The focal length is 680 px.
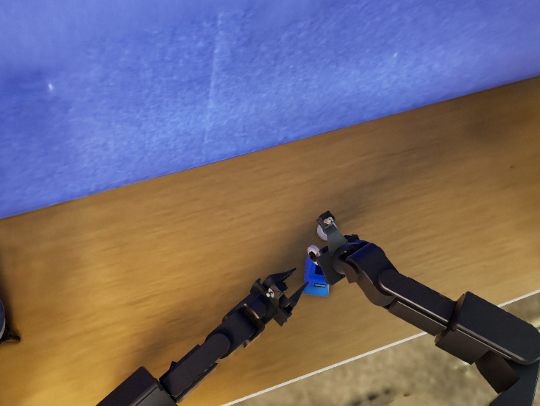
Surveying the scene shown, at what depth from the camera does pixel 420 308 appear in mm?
1219

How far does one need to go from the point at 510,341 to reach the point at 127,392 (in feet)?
2.32

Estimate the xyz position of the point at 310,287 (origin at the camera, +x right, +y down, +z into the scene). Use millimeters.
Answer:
(91, 192, 1540)

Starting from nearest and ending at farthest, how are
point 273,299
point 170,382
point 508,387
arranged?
point 508,387 < point 170,382 < point 273,299

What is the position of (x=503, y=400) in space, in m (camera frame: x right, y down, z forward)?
(0.399, 0.337, 1.137)

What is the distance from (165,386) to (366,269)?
441 millimetres

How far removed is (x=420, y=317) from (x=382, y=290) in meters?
0.09

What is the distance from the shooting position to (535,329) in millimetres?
1206

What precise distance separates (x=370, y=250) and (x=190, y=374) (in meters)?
0.42

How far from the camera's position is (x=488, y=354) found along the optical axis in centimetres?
122.0

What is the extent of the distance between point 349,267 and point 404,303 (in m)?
0.12

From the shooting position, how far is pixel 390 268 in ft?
4.12

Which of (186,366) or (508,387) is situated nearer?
(508,387)

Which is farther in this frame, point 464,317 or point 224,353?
point 224,353

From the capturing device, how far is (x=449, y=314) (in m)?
1.22

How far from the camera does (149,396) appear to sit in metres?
1.25

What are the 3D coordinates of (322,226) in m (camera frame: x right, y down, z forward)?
(0.104, 0.047, 1.339)

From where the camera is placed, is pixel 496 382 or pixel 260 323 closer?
pixel 496 382

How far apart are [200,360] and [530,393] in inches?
23.95

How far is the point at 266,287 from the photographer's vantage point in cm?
143.4

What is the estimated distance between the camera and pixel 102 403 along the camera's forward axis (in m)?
1.29

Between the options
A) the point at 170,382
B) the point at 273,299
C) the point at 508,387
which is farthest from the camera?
the point at 273,299

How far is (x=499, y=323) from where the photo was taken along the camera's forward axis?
1.20 m
